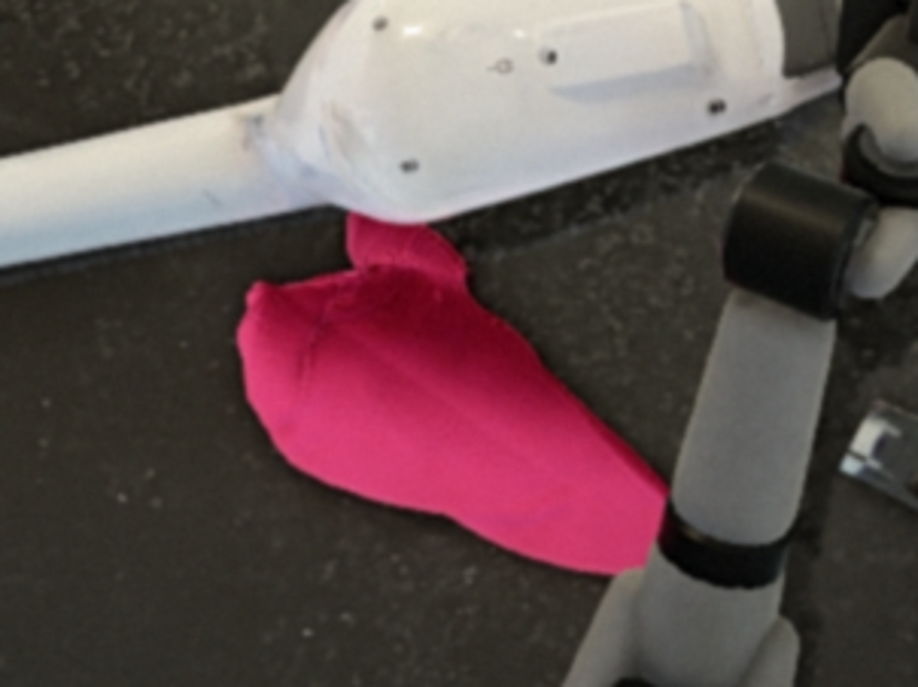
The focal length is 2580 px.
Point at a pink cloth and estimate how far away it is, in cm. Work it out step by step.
Location: (384, 332)
Opposite edges: (306, 283), (560, 565)
Size in the image = √((560 - 306)² + (565 - 283)²) = 380 px
Real size ≈ 21.4 cm
Depth = focal length × real size / size in the image = 2580 × 21.4 / 380 = 145.3 cm
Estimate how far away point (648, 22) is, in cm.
138.5
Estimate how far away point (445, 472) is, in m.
1.454
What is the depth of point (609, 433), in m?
1.448
